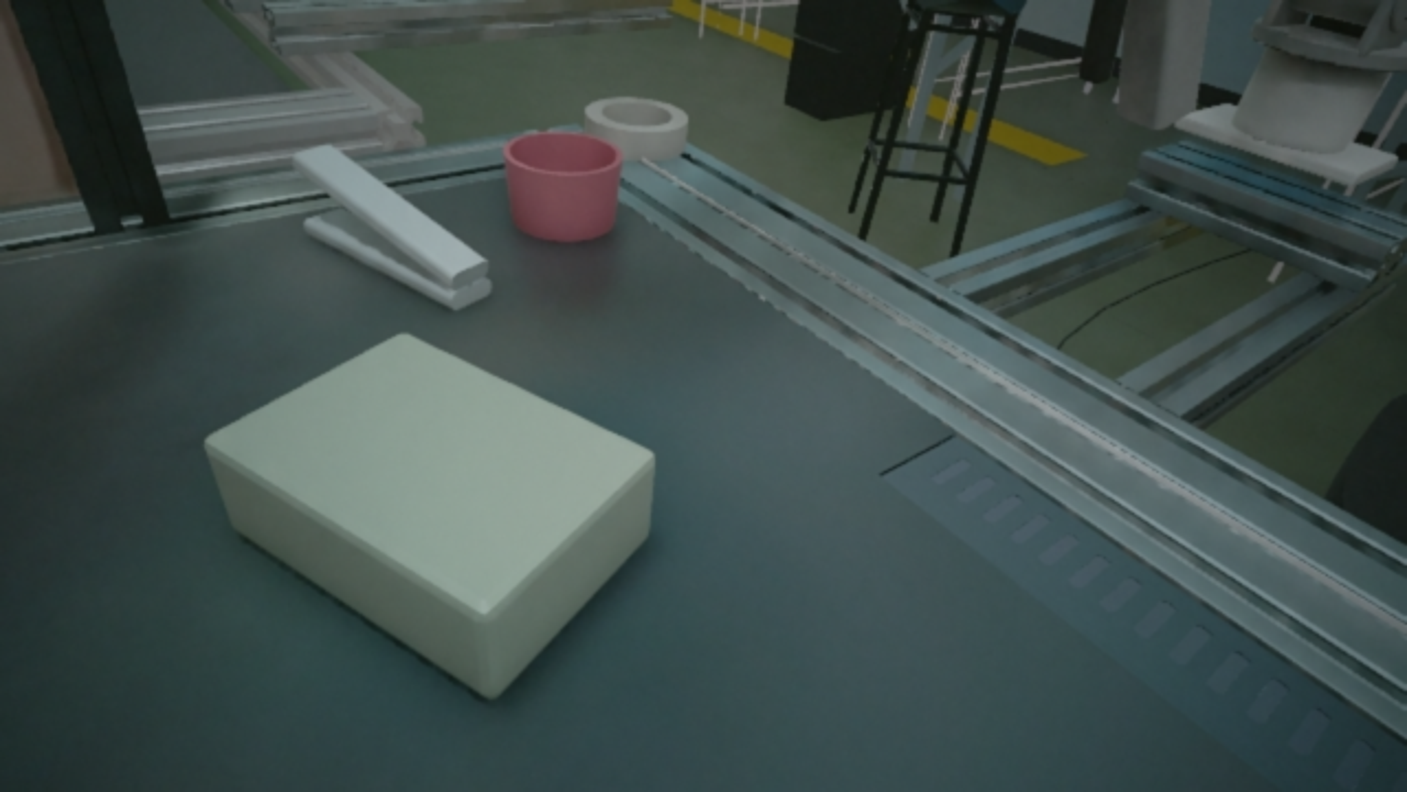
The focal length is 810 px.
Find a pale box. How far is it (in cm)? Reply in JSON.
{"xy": [484, 535], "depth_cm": 19.6}
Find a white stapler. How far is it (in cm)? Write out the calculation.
Pixel: (412, 258)
Edge pixels: (362, 263), (407, 202)
Size in the image = √((407 − 362)² + (263 − 202)²) = 76 px
Real size ≈ 3.4 cm
Depth = focal length × real size / size in the image = 810 × 3.4 / 76 = 36.2 cm
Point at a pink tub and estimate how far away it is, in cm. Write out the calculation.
Pixel: (561, 203)
Edge pixels: (508, 187), (619, 187)
Size in the image = 619 − 508 = 111 px
Real size ≈ 5.3 cm
Depth = focal length × real size / size in the image = 810 × 5.3 / 111 = 38.7 cm
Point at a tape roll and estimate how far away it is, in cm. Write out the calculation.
Pixel: (643, 133)
Edge pixels: (584, 128), (688, 128)
Size in the image = 688 − 584 = 104 px
Real size ≈ 6.3 cm
Depth = focal length × real size / size in the image = 810 × 6.3 / 104 = 49.1 cm
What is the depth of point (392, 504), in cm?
20.1
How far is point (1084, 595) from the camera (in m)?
0.249
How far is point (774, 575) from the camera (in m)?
0.243
